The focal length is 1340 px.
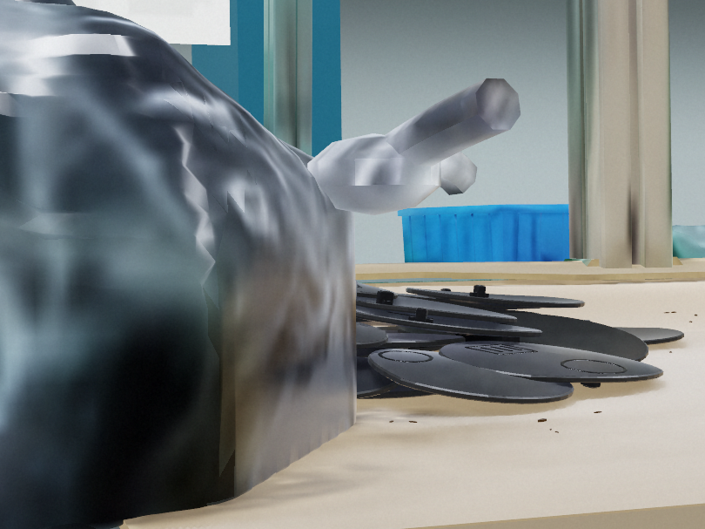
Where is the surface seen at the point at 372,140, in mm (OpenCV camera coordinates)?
(4, -26, 285)

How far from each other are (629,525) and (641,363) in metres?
0.182

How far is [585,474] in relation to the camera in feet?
0.805

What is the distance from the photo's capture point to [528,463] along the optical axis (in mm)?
258

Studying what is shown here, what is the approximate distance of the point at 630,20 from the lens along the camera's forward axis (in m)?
0.689

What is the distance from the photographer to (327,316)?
285mm

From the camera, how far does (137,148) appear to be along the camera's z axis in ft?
0.731

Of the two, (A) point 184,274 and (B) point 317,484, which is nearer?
(A) point 184,274

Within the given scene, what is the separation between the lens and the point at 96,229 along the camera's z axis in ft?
0.691

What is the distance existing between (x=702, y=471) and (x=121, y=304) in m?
0.113

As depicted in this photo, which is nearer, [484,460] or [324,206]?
[484,460]

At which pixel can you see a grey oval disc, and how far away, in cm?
(507,361), 36.2 cm

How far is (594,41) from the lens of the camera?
26.89 inches

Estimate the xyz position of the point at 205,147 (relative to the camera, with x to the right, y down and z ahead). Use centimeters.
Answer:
(-2.6, -2.0, 23.4)

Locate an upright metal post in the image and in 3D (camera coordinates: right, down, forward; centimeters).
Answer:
(599, 116), at (12.5, -7.5, 68.0)

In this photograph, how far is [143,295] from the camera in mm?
209

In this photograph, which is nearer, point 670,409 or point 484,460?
point 484,460

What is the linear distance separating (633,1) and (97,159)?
519mm
